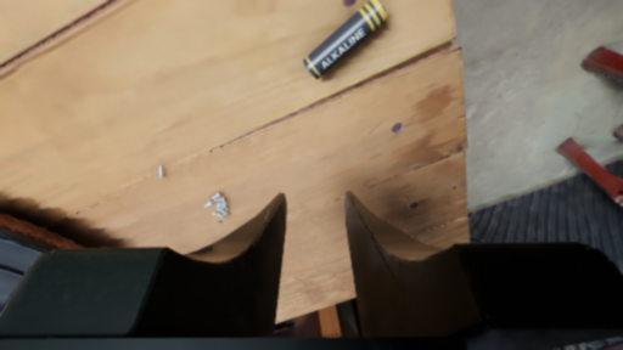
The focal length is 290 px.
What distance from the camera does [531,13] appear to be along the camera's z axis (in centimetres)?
62.5

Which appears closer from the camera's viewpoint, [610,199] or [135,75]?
[135,75]

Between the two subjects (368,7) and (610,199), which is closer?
(368,7)

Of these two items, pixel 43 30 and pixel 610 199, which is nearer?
pixel 43 30

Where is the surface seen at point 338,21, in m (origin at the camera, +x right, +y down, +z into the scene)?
(0.015, -0.086, 0.160)

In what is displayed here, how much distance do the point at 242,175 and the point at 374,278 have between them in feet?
0.504

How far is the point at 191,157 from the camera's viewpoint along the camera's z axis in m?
0.204

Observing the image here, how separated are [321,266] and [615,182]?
3.001 ft

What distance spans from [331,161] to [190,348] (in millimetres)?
196

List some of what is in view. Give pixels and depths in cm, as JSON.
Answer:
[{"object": "long red strip", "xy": [578, 158], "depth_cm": 84.9}]

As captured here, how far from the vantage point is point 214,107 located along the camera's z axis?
18.2cm

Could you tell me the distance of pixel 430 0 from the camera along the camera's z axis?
0.159 meters

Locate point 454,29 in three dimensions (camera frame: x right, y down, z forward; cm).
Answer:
(8.6, -8.7, 17.1)

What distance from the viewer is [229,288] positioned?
2.61 inches

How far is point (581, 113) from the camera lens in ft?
2.730

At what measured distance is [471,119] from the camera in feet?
2.580

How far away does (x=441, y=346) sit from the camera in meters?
0.031

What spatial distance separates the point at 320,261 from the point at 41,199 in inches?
9.62
